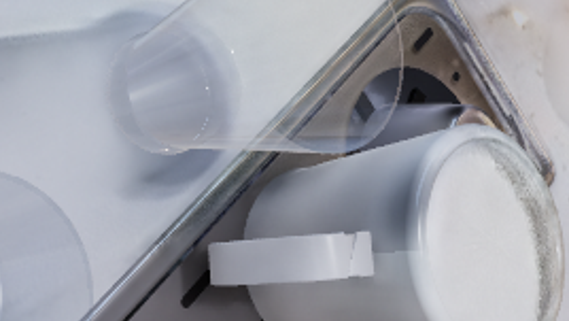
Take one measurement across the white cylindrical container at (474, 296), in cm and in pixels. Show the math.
Real size: about 13.3 cm
Opposite edges: (248, 215), (564, 259)
Size in pixels = sqrt((564 - 248)^2 + (259 - 215)^2) = 319 px
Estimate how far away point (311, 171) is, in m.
0.377
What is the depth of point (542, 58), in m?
0.560
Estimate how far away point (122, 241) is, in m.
0.342
